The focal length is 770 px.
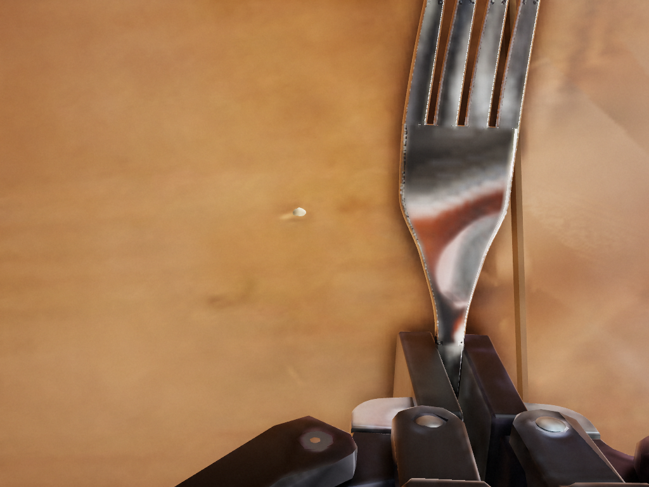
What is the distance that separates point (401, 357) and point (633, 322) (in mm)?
52

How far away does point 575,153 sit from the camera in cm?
15.6

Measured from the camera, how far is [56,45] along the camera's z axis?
15.0 centimetres

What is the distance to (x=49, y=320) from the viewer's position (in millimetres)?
165

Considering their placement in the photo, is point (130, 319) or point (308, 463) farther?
point (130, 319)

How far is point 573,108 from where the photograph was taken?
15.4 centimetres

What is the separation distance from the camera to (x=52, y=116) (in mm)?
153

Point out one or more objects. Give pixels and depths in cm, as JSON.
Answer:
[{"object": "metal utensil", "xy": [454, 194], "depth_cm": 15.6}]

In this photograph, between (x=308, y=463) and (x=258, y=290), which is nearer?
(x=308, y=463)

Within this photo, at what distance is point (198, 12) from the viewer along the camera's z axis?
0.486ft

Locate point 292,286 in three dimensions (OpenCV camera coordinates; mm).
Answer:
(-7, 9, 163)

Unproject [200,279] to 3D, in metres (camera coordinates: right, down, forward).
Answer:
(-0.026, 0.008, 0.163)

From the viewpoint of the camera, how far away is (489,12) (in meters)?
0.138

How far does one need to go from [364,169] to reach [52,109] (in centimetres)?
6.3

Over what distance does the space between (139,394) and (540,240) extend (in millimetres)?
93

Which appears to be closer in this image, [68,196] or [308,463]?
[308,463]

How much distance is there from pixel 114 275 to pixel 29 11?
0.055 m

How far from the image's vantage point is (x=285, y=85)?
0.152 meters
